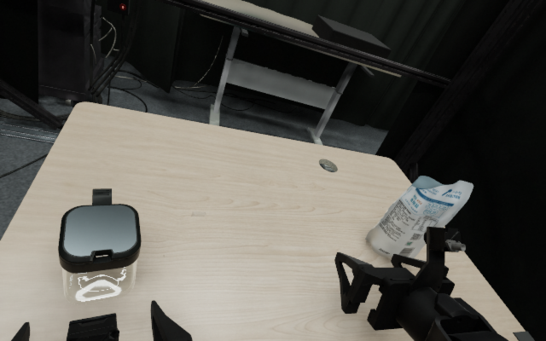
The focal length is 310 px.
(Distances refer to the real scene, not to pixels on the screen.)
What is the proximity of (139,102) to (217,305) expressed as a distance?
1684 mm

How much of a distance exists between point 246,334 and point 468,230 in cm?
162.7

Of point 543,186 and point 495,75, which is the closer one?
point 543,186

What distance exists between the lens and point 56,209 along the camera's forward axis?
41.8 centimetres

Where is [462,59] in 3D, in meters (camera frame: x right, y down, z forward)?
(0.927, -0.544, 1.504)

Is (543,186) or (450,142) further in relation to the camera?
(450,142)

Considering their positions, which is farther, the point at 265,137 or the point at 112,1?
the point at 112,1

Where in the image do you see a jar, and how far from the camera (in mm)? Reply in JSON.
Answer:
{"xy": [100, 228], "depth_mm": 320}

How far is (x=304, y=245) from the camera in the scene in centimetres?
52.2

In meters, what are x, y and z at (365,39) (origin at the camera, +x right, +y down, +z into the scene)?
(0.549, -0.776, 1.826)

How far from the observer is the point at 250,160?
2.151 feet

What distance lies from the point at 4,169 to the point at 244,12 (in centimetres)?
133.3

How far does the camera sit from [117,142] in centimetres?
55.8

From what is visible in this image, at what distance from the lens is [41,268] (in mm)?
355

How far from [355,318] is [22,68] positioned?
1.692 metres

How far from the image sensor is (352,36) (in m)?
1.764

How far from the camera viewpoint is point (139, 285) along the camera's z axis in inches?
14.89

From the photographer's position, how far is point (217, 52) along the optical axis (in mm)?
2045
